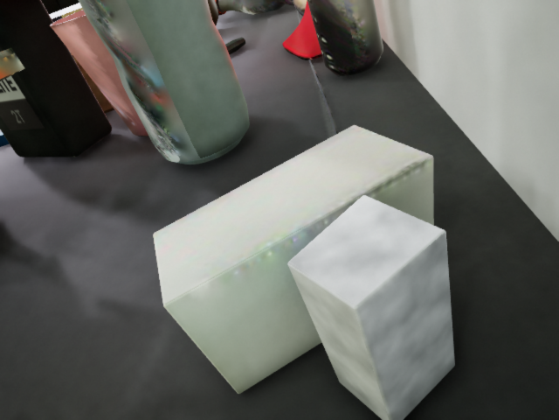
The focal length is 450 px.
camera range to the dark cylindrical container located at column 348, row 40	16.5 in
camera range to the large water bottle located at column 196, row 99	13.3 in
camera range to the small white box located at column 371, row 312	4.8 in
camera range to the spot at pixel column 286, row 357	7.4 in
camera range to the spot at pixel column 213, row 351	6.6 in
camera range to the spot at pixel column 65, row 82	18.5 in
